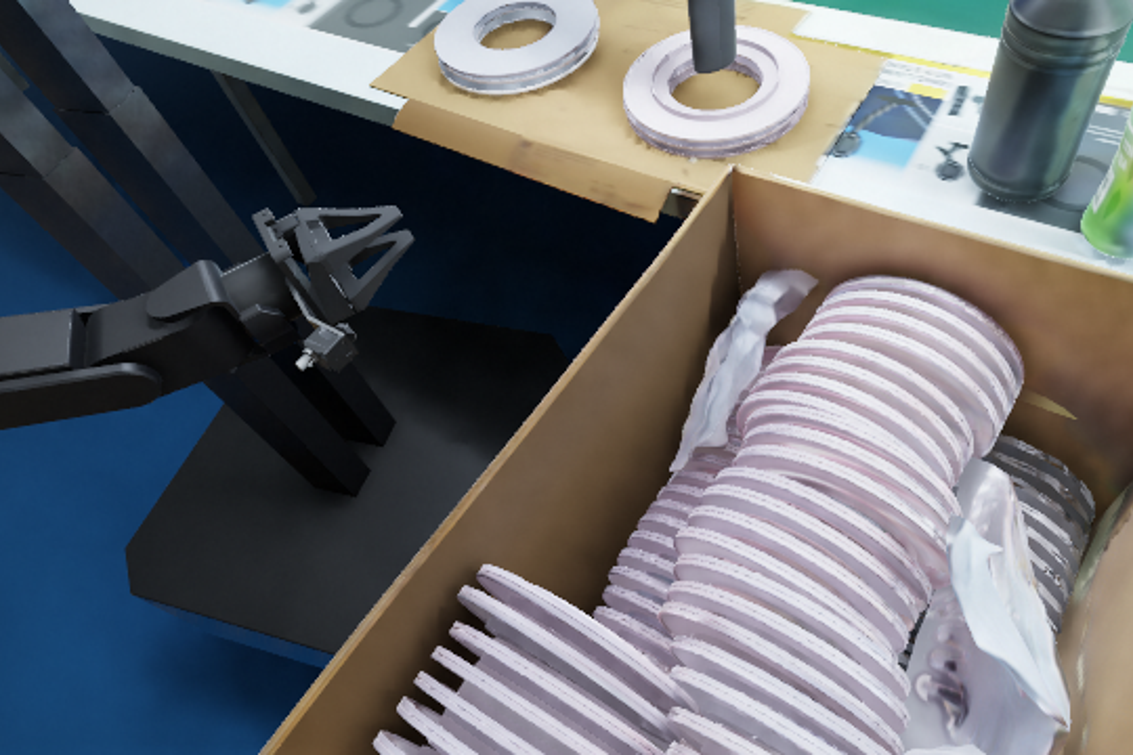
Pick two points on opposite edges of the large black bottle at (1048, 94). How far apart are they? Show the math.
True span ~ 8.6 cm
Edges: (988, 78), (1095, 107)
Span in the image = sqrt((1095 - 988)**2 + (107 - 78)**2) = 111 px
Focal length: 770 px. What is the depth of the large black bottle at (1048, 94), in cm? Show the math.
Distance from the camera = focal length * true span / span in the image = 770 * 8.6 / 111 = 59.7 cm
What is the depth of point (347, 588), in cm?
114.6
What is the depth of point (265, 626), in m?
1.128
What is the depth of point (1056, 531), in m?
0.708
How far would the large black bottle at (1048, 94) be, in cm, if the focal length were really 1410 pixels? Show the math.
Distance from the camera = focal length * true span / span in the image = 1410 * 8.6 / 111 = 109.2 cm
